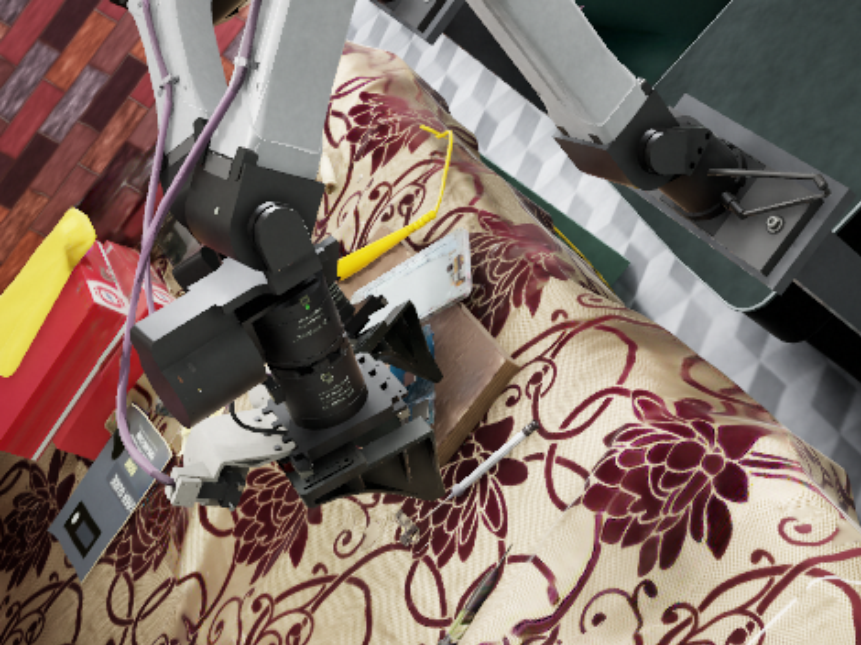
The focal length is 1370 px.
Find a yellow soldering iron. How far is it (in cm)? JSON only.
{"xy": [367, 257], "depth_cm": 141.0}
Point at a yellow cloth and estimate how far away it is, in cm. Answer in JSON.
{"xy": [63, 240], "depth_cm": 164.7}
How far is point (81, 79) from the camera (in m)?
1.624
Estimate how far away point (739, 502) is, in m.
1.024
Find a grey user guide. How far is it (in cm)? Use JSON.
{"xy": [87, 523], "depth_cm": 160.9}
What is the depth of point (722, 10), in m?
1.605
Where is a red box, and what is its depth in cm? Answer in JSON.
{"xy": [39, 387], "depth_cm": 160.1}
